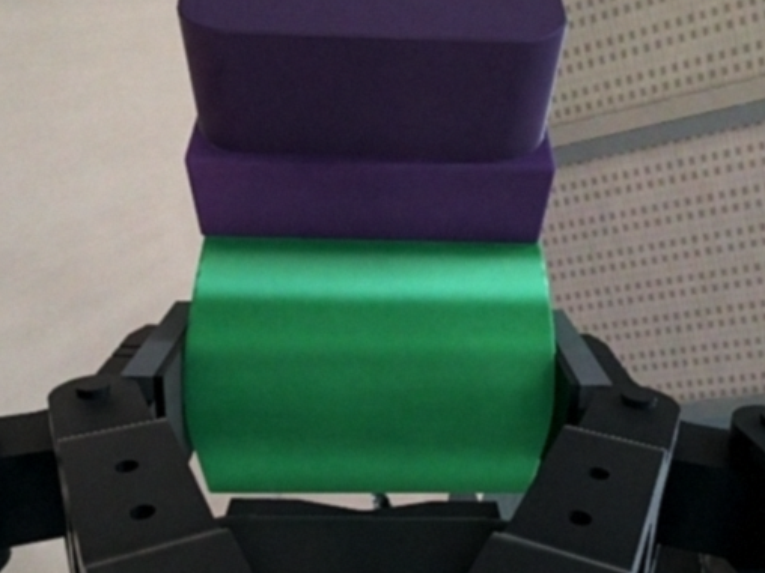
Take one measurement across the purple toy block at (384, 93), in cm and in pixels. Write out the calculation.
Real size ≈ 5.6 cm
Edge pixels: (193, 89), (551, 97)
Size in pixels = sqrt((551 - 193)^2 + (97 - 89)^2) = 358 px
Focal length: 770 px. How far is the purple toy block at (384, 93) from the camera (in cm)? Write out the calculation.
Distance = focal length * real size / size in pixels = 770 * 5.6 / 358 = 12.0 cm
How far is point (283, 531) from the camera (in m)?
0.082
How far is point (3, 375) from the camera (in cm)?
22.5
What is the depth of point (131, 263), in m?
0.283
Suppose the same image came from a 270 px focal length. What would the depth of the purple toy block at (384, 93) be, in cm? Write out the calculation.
Distance = focal length * real size / size in pixels = 270 * 5.6 / 358 = 4.2 cm
